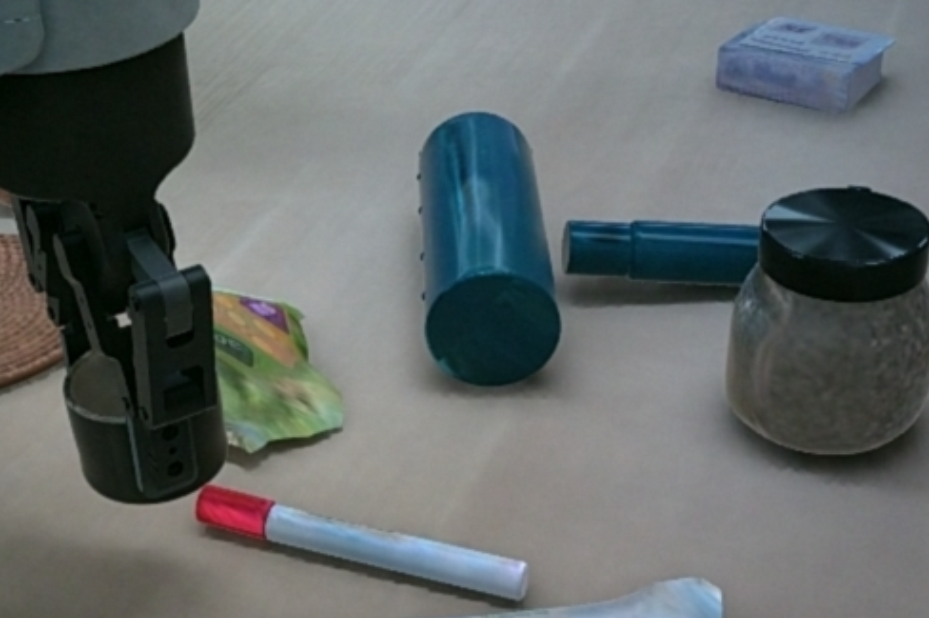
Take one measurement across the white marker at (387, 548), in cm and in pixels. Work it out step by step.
Physical size ≈ 11.1 cm
Opposite edges: (266, 520), (526, 582)
Apparent size = √((526 - 266)² + (582 - 520)²) = 267 px
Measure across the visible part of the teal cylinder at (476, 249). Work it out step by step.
Physical size ≈ 6.1 cm
Opposite edges: (420, 254), (547, 243)
Apparent size = √((547 - 420)² + (254 - 243)²) = 127 px
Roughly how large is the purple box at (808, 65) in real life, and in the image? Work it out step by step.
Physical size ≈ 9.8 cm
Opposite edges: (717, 49), (879, 78)
Apparent size = √((879 - 717)² + (78 - 49)²) = 165 px
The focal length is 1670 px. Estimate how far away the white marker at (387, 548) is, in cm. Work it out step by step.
Distance from the camera = focal length · physical size / apparent size = 1670 · 11.1 / 267 = 69.4 cm
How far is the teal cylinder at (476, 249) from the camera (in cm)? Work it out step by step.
Distance from the camera = focal length · physical size / apparent size = 1670 · 6.1 / 127 = 80.2 cm
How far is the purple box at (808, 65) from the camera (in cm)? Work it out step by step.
Distance from the camera = focal length · physical size / apparent size = 1670 · 9.8 / 165 = 99.2 cm
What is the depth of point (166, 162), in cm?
54.6
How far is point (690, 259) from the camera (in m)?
0.821
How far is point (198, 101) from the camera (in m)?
1.085
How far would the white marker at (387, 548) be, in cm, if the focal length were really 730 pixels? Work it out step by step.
Distance from the camera = focal length · physical size / apparent size = 730 · 11.1 / 267 = 30.3 cm
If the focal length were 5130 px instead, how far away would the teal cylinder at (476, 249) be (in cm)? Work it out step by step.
Distance from the camera = focal length · physical size / apparent size = 5130 · 6.1 / 127 = 246.4 cm
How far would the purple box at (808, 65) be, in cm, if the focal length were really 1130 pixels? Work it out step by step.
Distance from the camera = focal length · physical size / apparent size = 1130 · 9.8 / 165 = 67.1 cm
